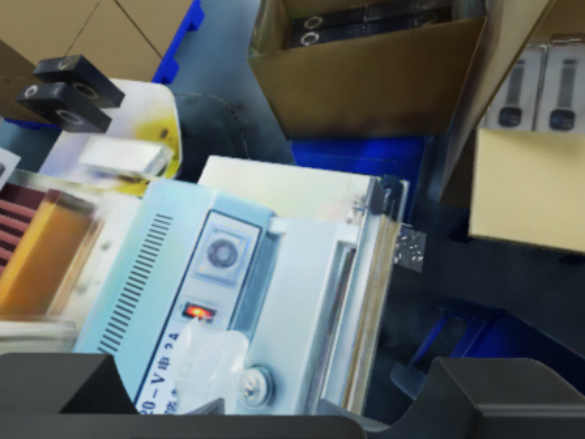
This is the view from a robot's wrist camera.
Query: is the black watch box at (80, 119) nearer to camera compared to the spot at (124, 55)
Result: Yes
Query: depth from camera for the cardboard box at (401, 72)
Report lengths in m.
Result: 0.443 m
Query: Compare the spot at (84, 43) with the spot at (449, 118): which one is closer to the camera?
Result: The spot at (449, 118)
